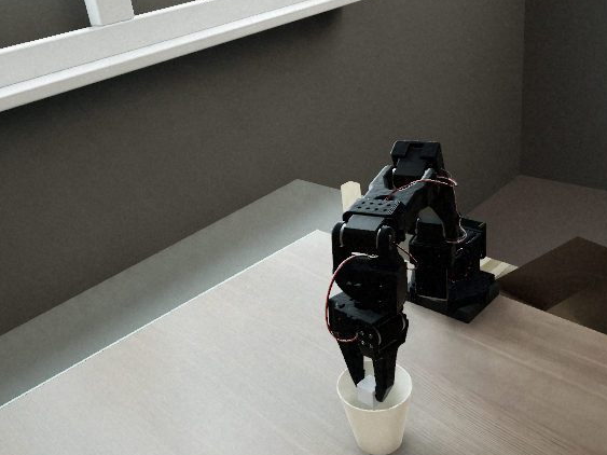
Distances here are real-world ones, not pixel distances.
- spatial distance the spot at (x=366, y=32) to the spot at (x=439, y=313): 1.27 metres.
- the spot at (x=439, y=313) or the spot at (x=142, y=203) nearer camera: The spot at (x=439, y=313).
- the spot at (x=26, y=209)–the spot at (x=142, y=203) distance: 0.27 metres.
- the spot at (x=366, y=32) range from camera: 1.87 metres.
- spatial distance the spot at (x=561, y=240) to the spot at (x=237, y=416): 1.95 metres.
